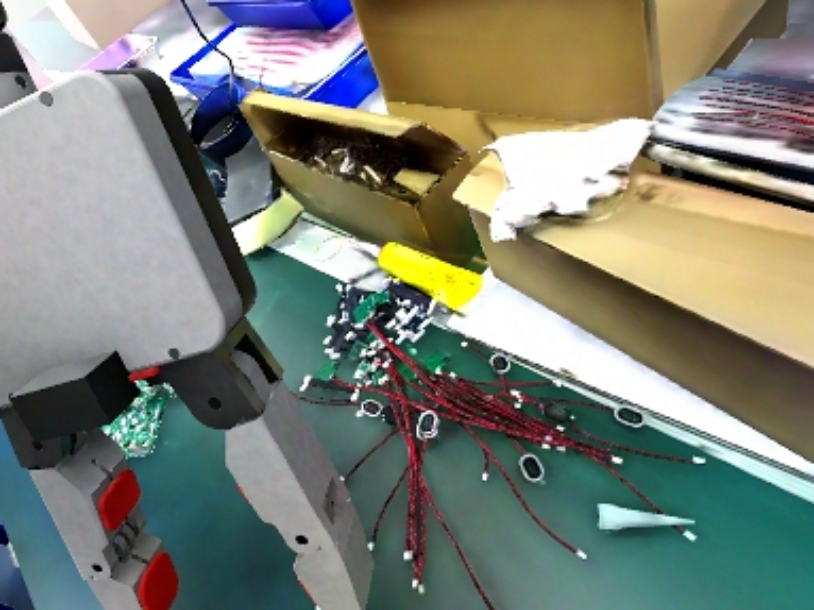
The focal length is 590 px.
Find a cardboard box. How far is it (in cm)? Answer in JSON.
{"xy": [766, 285], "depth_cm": 27.2}
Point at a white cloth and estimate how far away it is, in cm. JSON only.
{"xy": [596, 171], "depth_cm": 34.9}
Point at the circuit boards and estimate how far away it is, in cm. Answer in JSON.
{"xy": [145, 430], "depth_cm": 54.8}
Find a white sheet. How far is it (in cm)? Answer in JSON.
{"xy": [606, 366], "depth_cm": 38.7}
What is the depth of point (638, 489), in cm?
33.6
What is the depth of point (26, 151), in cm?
21.9
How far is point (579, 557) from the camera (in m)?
0.328
